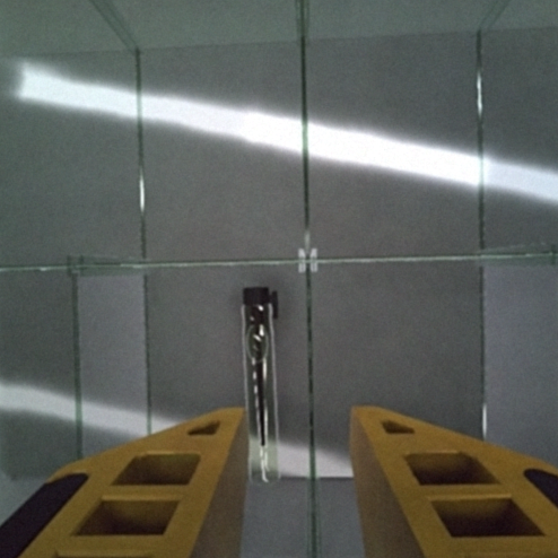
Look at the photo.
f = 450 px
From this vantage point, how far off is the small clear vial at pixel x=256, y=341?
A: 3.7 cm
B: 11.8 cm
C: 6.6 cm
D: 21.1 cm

B

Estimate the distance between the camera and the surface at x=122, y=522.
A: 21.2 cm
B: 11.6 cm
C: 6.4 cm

C

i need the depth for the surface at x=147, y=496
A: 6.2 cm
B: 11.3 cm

A

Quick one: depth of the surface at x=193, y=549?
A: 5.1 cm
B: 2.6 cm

A

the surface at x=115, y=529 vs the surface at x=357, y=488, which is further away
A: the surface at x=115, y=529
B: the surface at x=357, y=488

B

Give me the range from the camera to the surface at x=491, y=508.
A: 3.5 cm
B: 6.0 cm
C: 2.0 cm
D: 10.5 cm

B

